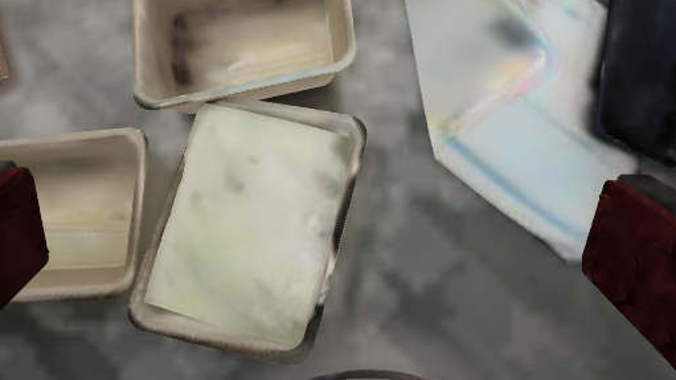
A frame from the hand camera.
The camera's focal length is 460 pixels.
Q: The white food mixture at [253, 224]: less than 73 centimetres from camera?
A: yep
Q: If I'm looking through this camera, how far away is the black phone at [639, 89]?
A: about 37.4 centimetres
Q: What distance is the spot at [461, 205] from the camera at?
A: about 37.6 centimetres
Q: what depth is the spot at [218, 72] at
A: about 40.4 centimetres
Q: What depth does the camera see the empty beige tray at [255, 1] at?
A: about 41.3 centimetres
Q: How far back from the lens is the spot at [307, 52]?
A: about 40.5 centimetres
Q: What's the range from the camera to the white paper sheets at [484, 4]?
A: about 40.5 centimetres
